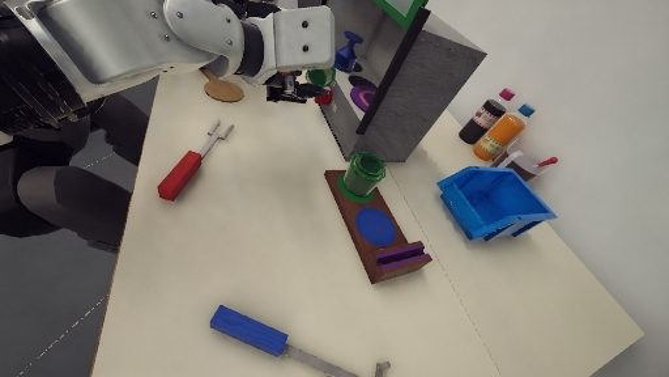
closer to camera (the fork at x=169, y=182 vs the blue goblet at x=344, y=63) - The fork
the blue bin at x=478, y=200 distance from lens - 54 centimeters
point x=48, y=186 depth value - 34 centimeters
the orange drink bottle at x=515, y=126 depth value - 60 centimeters
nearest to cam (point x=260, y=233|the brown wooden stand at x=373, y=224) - Point x=260, y=233
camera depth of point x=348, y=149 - 46 centimeters
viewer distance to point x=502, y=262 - 44 centimeters
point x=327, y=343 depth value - 26 centimeters
